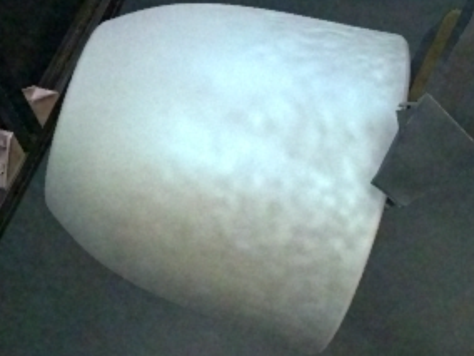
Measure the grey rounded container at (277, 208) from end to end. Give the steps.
Real size ≈ 11.2 cm
Endpoints: (60, 110), (385, 203)
Size in the image = sqrt((385 - 60)^2 + (203 - 110)^2) = 338 px
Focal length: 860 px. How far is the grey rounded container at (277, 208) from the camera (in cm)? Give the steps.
Distance from the camera = focal length * real size / size in the image = 860 * 11.2 / 338 = 28.5 cm
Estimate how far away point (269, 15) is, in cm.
30.9
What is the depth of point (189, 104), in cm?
27.9
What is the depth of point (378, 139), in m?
0.27
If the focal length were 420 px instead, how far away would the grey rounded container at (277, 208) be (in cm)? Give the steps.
Distance from the camera = focal length * real size / size in the image = 420 * 11.2 / 338 = 13.9 cm
